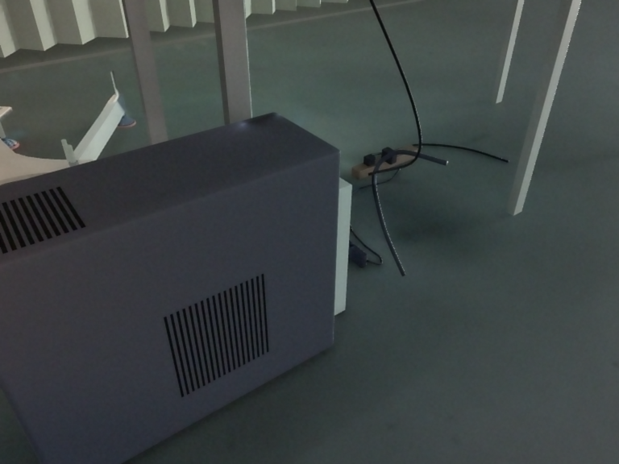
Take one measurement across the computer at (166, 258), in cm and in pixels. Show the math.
Real size ~ 43.3 cm
Endpoints: (137, 149), (209, 413)
Apparent size = sqrt((209 - 137)**2 + (413 - 149)**2) = 274 px
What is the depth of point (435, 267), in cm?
118.9
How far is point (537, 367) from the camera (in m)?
0.951
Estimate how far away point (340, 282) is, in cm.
101.7
